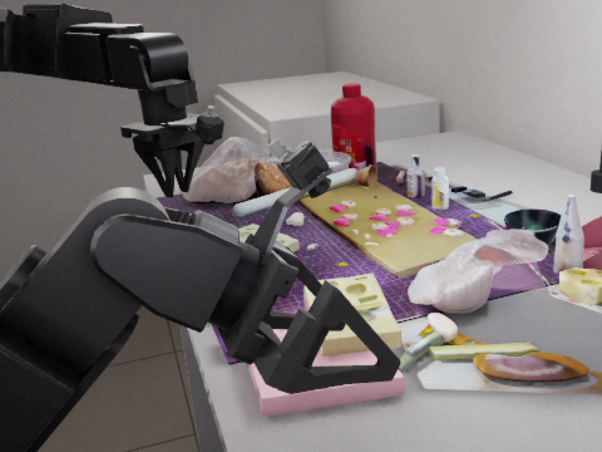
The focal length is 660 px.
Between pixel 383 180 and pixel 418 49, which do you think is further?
pixel 418 49

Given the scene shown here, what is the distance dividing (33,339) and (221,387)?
0.267 m

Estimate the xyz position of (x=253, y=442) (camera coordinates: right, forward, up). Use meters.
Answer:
(-0.039, 0.550, -0.179)

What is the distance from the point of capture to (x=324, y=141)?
5.261ft

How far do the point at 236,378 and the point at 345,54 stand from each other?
71.94 inches

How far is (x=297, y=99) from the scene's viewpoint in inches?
70.81

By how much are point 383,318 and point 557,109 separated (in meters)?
0.786

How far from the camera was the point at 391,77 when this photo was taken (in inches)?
76.92

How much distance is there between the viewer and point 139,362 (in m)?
2.127

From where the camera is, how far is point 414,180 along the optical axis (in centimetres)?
108.9

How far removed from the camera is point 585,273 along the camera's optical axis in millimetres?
756

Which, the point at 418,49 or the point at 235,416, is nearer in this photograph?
the point at 235,416

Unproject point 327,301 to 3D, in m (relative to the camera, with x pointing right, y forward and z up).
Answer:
(0.016, 0.377, -0.043)

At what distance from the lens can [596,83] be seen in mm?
1130

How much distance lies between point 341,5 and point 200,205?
1349mm

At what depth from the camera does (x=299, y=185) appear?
1.394ft

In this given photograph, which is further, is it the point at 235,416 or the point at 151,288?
the point at 235,416

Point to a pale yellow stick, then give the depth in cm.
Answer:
[497,349], 63.7 cm
